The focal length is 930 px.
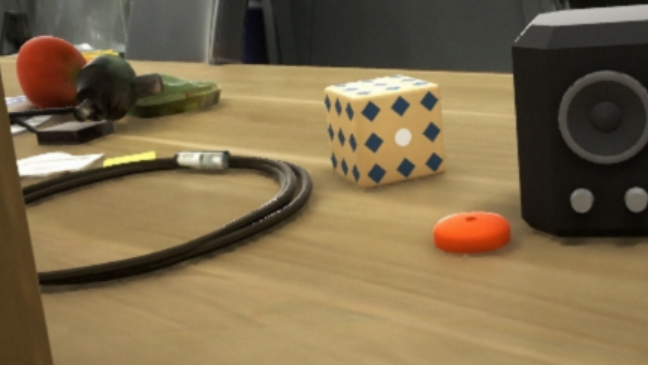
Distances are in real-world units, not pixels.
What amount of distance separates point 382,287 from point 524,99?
11.2 centimetres

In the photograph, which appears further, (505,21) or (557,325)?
(505,21)

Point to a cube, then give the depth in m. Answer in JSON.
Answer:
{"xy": [406, 115], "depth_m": 0.545}

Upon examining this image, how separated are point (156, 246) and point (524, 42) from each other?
0.215 m

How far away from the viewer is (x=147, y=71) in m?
1.202

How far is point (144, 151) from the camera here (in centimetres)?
72.3

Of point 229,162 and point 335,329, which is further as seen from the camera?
point 229,162

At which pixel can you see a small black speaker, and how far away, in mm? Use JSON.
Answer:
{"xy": [576, 97], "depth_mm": 406}

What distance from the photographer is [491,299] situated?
1.226 ft

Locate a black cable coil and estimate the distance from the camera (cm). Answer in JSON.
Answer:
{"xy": [271, 166], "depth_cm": 60.1}

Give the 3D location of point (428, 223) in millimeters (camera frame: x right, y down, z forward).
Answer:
(54, 21, 477)

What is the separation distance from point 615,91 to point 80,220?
31.7 cm

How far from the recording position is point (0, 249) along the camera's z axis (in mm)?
196

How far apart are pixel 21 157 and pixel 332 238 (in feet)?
1.226

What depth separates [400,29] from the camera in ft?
4.764

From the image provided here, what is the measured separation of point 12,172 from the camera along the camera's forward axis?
7.93 inches

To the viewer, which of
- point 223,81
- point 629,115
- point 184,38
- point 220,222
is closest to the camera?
point 629,115

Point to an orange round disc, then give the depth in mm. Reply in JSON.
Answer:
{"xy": [484, 235], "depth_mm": 425}

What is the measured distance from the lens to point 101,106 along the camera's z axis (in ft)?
2.634

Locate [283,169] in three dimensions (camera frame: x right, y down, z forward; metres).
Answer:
(-0.025, -0.008, 0.580)

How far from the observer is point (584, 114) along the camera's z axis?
0.408m
